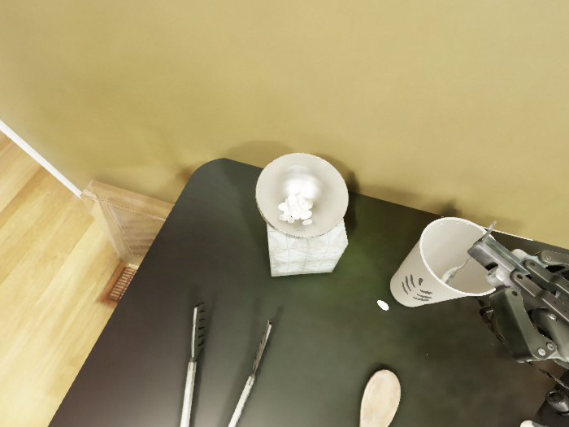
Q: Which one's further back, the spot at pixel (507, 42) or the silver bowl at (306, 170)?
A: silver bowl at (306, 170)
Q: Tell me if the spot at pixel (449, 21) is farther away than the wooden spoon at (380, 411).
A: No
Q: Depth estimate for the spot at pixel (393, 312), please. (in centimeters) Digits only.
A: 48.2
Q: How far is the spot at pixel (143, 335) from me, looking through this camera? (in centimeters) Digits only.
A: 46.0
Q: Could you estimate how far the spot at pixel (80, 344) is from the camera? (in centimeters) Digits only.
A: 111.5
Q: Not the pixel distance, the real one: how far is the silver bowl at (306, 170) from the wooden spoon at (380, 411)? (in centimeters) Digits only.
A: 35.4
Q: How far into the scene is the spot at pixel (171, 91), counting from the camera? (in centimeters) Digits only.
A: 50.3
